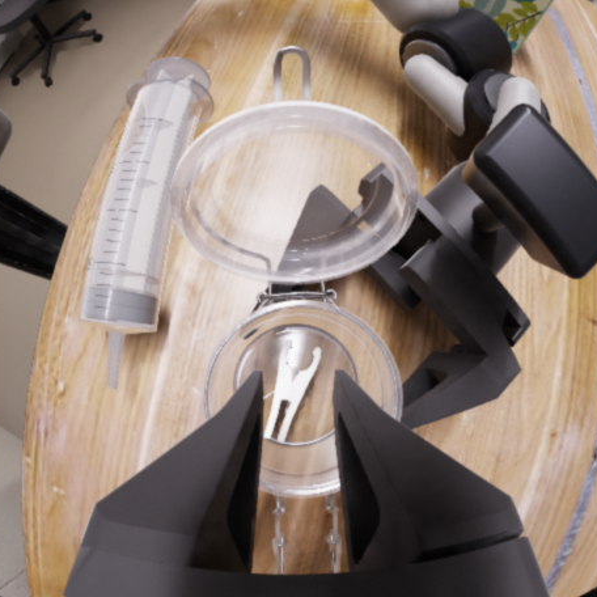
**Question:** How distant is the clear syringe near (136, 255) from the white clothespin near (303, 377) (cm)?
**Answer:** about 11.4 cm

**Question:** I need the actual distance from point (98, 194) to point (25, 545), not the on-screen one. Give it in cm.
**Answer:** about 31.3 cm

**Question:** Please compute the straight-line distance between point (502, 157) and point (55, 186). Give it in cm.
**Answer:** about 159.3 cm

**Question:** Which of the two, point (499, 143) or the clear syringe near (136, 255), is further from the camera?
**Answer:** the clear syringe near (136, 255)

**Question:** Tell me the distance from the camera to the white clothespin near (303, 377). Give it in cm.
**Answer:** about 18.7 cm

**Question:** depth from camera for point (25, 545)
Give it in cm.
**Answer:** about 17.4 cm

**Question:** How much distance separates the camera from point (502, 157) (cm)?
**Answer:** about 6.3 cm

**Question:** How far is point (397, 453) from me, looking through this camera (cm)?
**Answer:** about 6.0 cm

